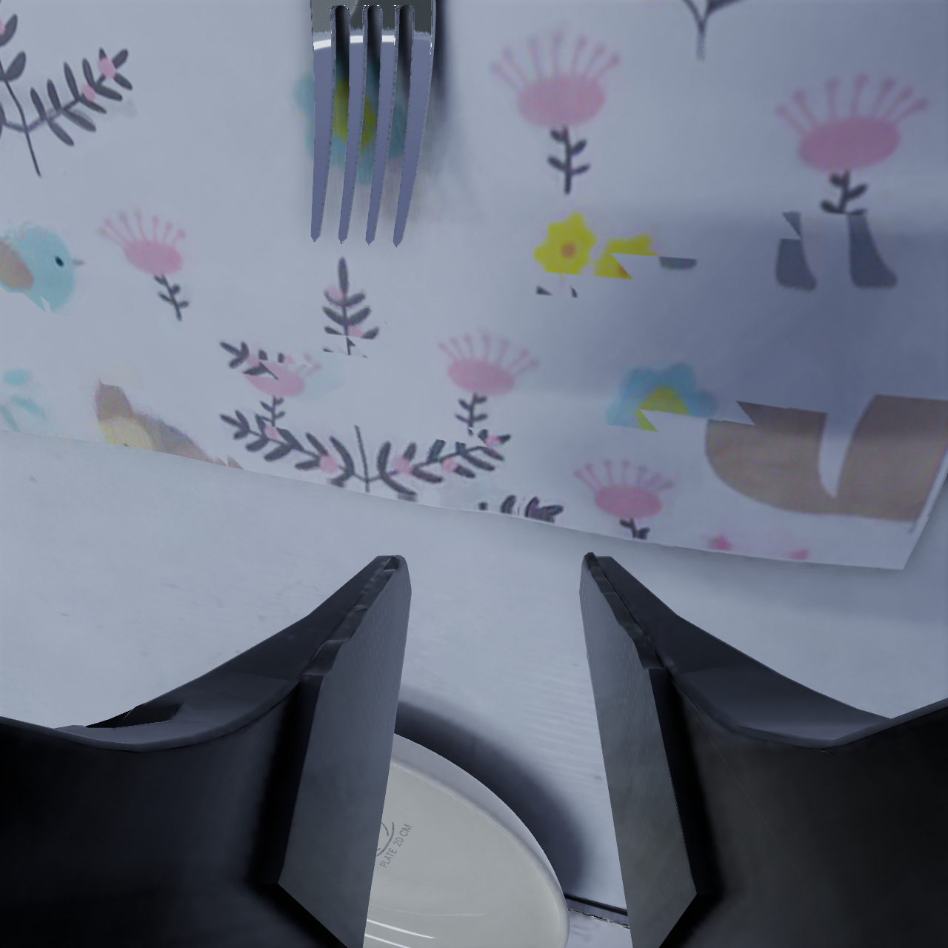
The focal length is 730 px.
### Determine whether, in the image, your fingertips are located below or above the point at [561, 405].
below

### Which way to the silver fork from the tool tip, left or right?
left

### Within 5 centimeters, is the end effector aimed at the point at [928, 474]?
no

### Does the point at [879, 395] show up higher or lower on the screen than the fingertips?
higher

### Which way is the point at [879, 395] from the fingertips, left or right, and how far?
right by 8.7 centimeters

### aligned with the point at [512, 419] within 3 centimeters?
yes

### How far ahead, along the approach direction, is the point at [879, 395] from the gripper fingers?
4.0 centimeters

